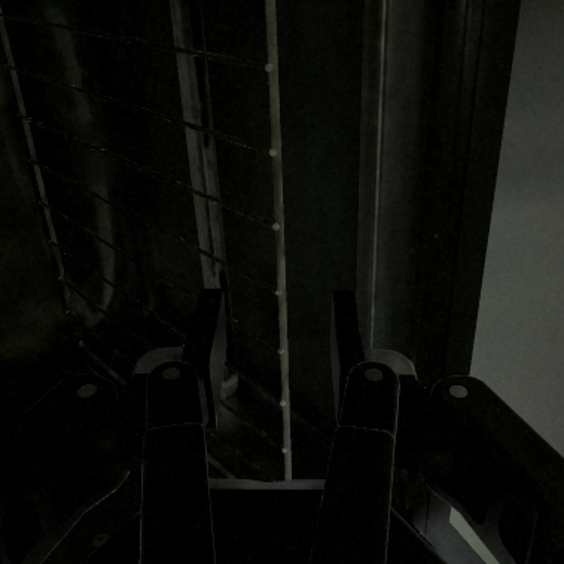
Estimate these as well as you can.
1. how much to move the arm left or right and up or down so it lines up with the oven wire rack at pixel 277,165
Correction is 0.0 cm to the left and 4.1 cm up.
2. how much to move the arm left or right and up or down so it lines up with the spot at pixel 430,98
Correction is 5.0 cm to the right and 5.3 cm up.
3. Measure how far the spot at pixel 134,183 is from the gripper's fingertips.
The gap is 21.5 cm.
